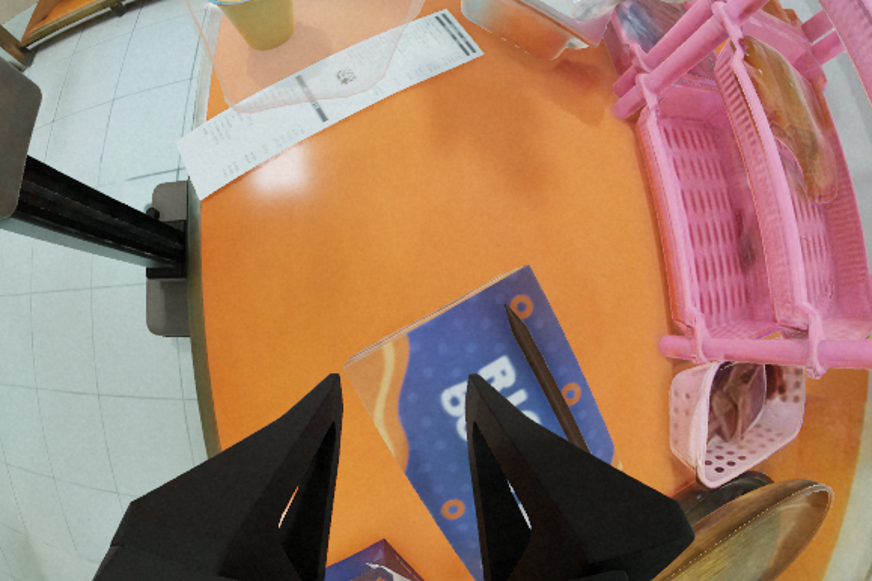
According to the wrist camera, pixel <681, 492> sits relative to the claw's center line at 28.2 cm down.
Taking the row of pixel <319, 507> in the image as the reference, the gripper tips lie above it.
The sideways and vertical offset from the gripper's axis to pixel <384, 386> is 1.0 cm left and 4.5 cm down.
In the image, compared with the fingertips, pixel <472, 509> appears lower.
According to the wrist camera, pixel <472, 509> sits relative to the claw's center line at 10.6 cm down.
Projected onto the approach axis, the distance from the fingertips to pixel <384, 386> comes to 5.2 cm.
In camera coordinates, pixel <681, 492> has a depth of 32.0 cm.
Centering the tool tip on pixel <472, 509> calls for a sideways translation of 3.4 cm right.
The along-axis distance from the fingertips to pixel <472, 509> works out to 1.8 cm.
